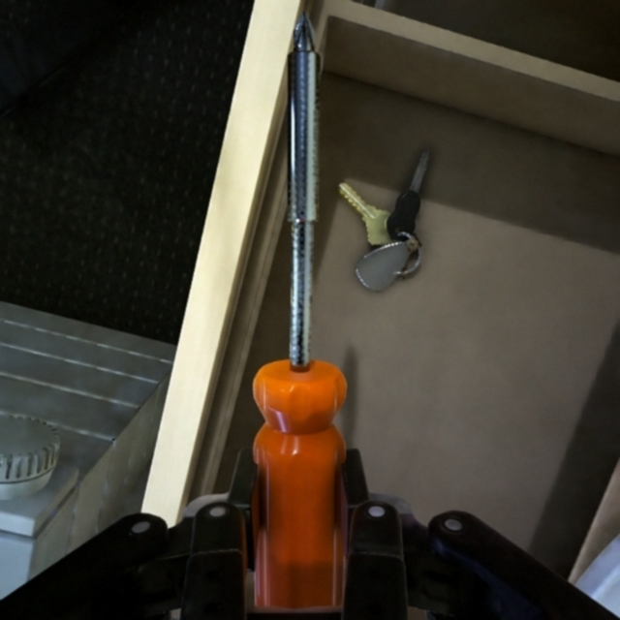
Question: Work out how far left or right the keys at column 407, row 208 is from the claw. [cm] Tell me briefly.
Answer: Approximately 6.6 centimeters to the right.

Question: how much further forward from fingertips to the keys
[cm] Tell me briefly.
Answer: Around 17.4 centimeters forward.

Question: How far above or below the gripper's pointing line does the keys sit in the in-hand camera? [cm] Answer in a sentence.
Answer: Jog 9.1 centimeters up.

